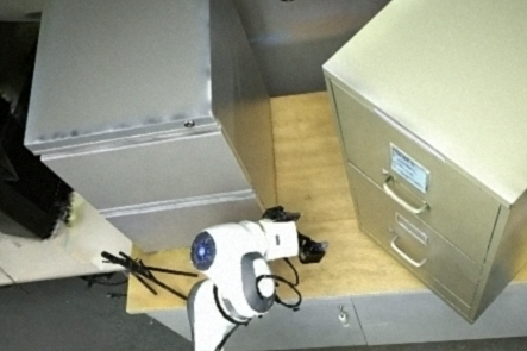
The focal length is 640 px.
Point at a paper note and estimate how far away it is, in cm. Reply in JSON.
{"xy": [414, 171], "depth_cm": 109.2}
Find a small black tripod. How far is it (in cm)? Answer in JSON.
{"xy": [136, 267], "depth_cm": 160.4}
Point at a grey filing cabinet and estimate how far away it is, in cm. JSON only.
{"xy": [132, 123], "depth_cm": 120.7}
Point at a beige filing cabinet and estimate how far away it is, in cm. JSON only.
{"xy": [516, 39], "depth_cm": 102.6}
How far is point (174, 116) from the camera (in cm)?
119.6
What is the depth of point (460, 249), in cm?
121.9
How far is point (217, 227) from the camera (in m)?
1.143
